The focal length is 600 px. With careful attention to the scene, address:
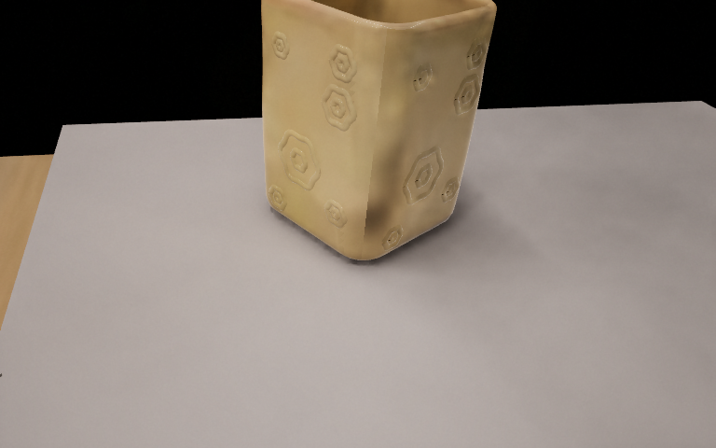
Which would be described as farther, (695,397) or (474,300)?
(474,300)

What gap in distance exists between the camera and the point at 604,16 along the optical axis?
4.813 feet

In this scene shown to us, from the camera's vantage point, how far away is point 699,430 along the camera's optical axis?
214mm

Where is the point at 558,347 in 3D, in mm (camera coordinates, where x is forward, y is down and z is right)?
(243, 50, 81)

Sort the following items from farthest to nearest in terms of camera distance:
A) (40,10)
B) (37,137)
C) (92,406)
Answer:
(37,137), (40,10), (92,406)

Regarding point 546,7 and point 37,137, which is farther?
point 546,7

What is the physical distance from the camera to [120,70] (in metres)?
1.256

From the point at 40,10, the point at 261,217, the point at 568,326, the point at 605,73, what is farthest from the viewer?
the point at 605,73

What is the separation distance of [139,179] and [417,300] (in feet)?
0.547

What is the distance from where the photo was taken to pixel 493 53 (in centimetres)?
146.2

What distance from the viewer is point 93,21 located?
1.195m

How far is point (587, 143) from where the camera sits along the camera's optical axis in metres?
0.414

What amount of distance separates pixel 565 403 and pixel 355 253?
10.7 centimetres

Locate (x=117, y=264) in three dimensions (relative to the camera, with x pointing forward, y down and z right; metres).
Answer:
(0.263, 0.018, -0.105)

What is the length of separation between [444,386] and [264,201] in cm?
14.4

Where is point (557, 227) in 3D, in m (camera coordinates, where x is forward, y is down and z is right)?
(0.319, 0.002, 0.106)

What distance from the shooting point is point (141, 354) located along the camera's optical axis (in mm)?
221

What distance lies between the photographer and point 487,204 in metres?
0.333

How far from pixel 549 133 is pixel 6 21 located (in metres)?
1.119

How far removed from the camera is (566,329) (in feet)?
0.829

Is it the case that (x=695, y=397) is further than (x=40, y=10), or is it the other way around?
(x=40, y=10)

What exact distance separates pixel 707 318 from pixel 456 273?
11.2cm

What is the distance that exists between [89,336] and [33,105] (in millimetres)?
1193
